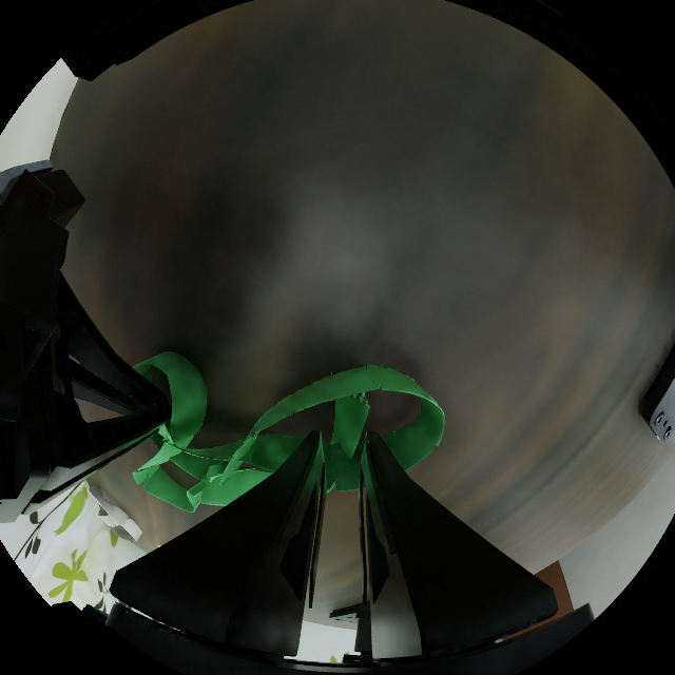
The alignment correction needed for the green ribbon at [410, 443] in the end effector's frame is 28 millimetres right and 5 millimetres down.
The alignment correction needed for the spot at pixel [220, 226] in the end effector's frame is 48 millimetres left and 77 millimetres up.
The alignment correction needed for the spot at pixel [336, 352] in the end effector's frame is 3 millimetres left and 28 millimetres up.
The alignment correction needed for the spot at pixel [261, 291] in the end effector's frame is 32 millimetres left and 51 millimetres up.
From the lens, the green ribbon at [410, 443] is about 101 millimetres away.
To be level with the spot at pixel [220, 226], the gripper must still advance 27 millimetres.
